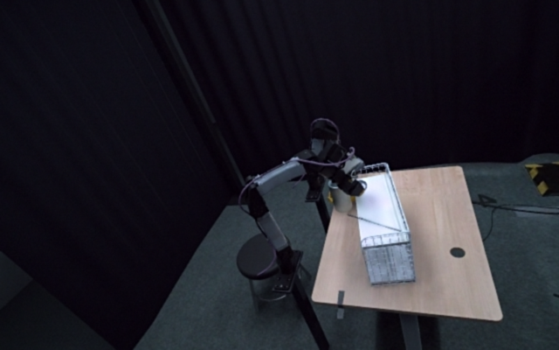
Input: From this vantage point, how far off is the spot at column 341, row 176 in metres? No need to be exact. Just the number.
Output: 1.1
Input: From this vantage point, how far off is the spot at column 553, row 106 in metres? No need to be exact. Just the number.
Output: 2.0
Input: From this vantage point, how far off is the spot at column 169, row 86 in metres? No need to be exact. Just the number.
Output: 2.5
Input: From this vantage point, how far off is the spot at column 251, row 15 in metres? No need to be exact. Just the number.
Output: 2.2
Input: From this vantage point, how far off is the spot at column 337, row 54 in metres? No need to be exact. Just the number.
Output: 2.2
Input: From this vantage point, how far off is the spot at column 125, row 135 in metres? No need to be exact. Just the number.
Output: 2.1
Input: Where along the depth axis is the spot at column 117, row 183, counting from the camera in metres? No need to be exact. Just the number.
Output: 2.0
